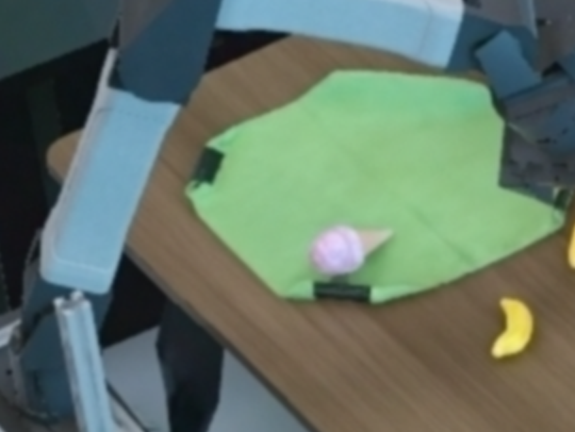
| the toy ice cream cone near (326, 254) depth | 2.87 meters |
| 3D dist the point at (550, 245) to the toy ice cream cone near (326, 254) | 0.19 meters |
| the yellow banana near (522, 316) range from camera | 2.81 meters |
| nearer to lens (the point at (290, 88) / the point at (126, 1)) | the point at (126, 1) |
